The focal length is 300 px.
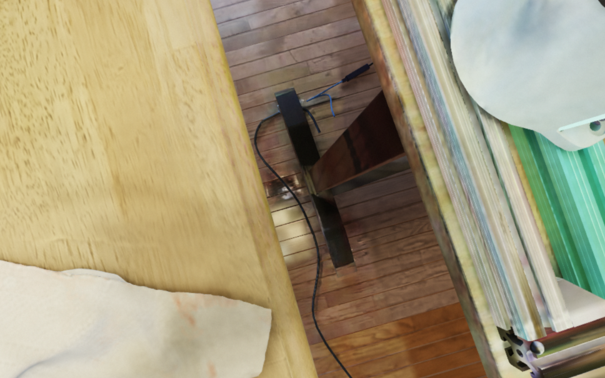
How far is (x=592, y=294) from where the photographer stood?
0.871 feet

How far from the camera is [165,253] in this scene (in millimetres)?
220

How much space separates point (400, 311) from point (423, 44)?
42.81 inches

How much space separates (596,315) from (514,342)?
0.198ft

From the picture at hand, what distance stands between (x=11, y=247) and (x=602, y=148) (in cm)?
47.1

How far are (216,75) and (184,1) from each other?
63 mm

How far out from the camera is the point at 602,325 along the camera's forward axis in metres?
0.263

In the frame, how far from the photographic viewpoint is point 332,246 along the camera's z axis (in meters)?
1.018

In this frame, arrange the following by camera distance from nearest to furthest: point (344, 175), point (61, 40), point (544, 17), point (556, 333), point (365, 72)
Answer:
point (544, 17) < point (61, 40) < point (556, 333) < point (344, 175) < point (365, 72)

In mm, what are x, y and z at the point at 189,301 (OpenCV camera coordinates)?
(-86, 85, 214)

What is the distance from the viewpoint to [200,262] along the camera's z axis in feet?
0.732

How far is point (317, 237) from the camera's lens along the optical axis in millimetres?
1143

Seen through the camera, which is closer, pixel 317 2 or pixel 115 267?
pixel 115 267

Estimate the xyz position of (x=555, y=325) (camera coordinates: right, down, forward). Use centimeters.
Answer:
(19.6, 10.9, 25.8)

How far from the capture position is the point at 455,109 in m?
0.265

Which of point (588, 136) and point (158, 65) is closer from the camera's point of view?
point (158, 65)

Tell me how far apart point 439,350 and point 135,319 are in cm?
124.3

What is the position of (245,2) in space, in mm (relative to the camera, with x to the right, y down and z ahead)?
(-228, -706, 1196)

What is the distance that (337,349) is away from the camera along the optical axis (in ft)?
3.647

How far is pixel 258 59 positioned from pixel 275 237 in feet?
3.578

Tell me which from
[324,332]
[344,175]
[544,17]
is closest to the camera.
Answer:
[544,17]

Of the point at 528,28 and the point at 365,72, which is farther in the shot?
the point at 365,72

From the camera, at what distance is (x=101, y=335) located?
0.667ft
